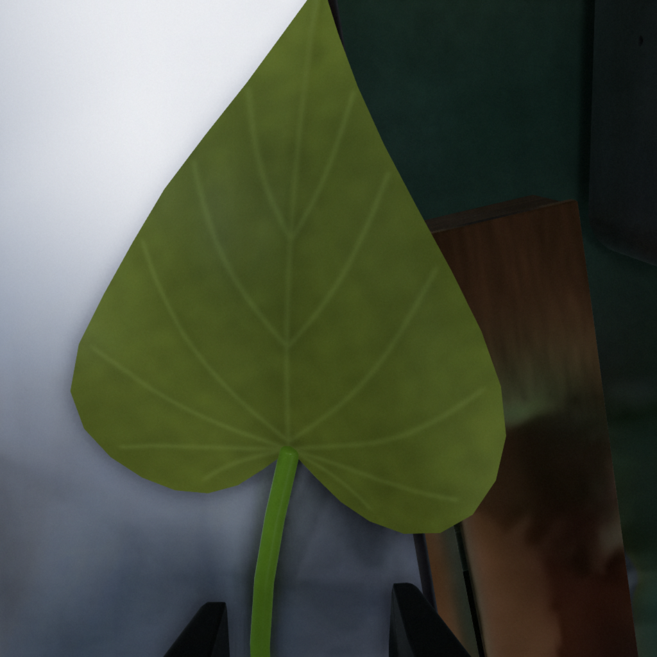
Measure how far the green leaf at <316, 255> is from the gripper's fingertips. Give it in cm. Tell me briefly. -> 5.4 centimeters.
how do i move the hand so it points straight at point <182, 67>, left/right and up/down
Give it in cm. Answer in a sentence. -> Shift it 1.6 centimeters left and 7.4 centimeters up.
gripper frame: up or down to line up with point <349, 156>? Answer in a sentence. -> It's up.
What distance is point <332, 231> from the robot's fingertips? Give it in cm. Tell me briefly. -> Close to 5.7 centimeters.
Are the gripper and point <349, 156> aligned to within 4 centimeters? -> Nope
